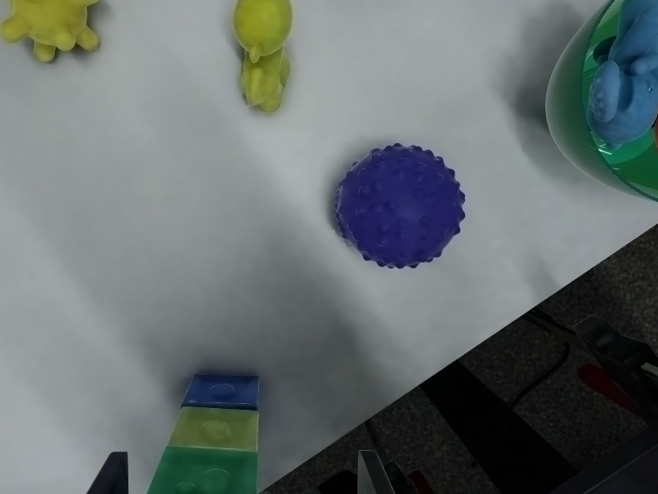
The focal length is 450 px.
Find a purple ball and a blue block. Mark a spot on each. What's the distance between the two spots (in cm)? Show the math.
Purple ball: at (412, 205), depth ≈ 27.4 cm
Blue block: at (241, 397), depth ≈ 33.3 cm
Gap in the image plane ≈ 17.6 cm
Depth gap = 33.3 - 27.4 = 5.9 cm
Distance = √(gap in the image plane² + depth gap²) = √(17.6² + 5.9²) = 18.6 cm
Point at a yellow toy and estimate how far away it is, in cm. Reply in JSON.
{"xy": [265, 14], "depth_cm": 27.5}
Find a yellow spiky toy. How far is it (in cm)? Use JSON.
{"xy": [57, 15], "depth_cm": 30.6}
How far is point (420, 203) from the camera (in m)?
0.27
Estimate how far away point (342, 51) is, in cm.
35.0
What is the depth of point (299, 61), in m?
0.35
